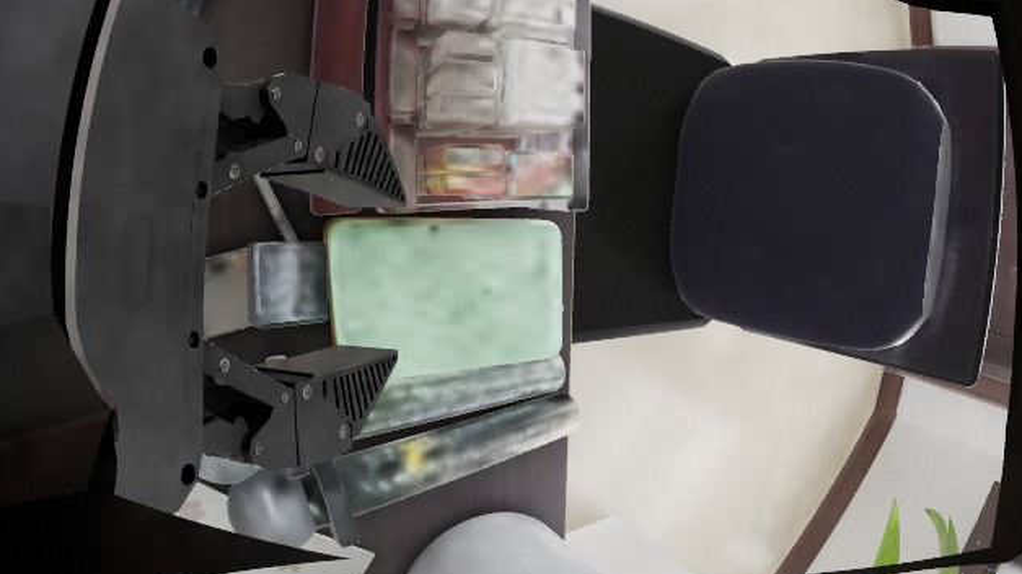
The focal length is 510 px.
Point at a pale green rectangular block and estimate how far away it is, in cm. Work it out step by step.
Position in the image: (413, 305)
Endpoints: (442, 218), (442, 371)
Size in the image = 371 - 218 = 153 px
True size ≈ 8.5 cm
Depth = focal length × true size / size in the image = 510 × 8.5 / 153 = 28.3 cm
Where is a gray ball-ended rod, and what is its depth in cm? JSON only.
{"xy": [486, 439], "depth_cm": 31.1}
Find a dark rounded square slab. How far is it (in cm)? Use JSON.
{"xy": [768, 242], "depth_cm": 57.9}
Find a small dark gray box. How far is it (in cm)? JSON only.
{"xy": [274, 294], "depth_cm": 22.6}
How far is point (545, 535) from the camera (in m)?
0.35
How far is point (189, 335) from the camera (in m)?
0.07
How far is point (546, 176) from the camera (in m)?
0.25
